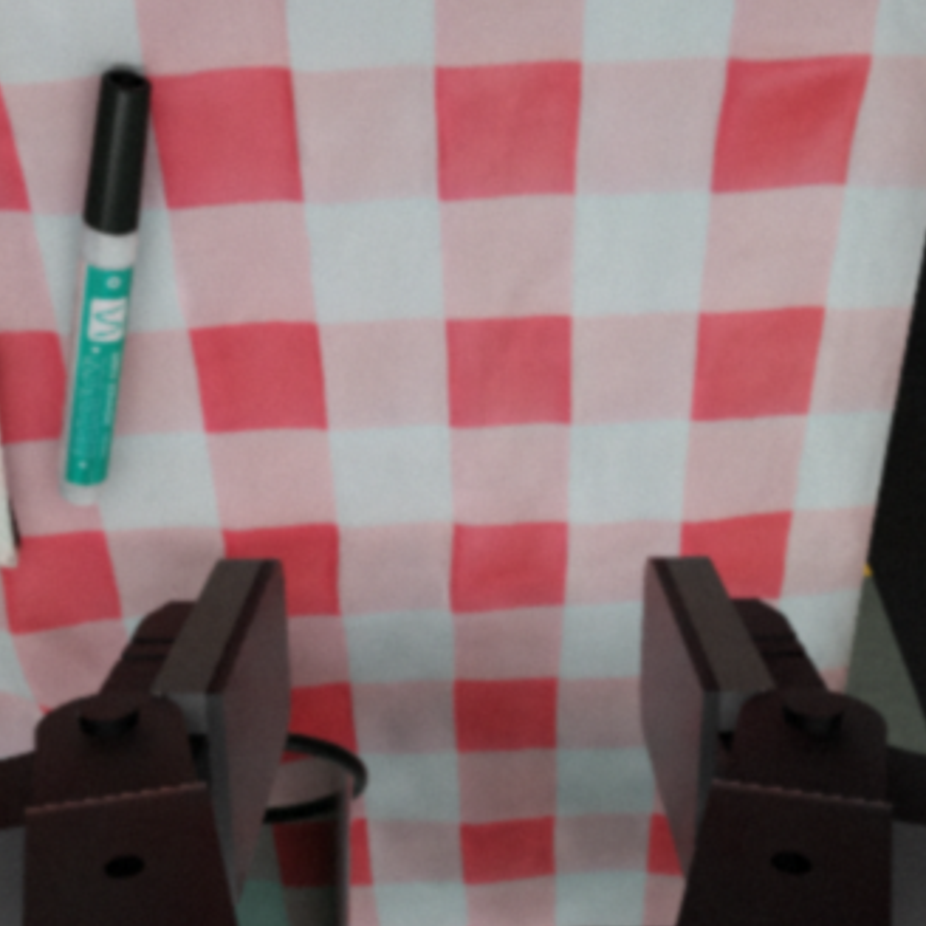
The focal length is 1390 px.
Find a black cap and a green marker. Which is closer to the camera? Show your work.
Black cap: at (131, 100), depth ≈ 37.8 cm
Green marker: at (100, 388), depth ≈ 43.5 cm
Compare the depths: 37.8 < 43.5
Closer: black cap
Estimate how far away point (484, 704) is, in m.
0.550
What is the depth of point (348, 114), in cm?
39.4
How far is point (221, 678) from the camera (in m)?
0.125
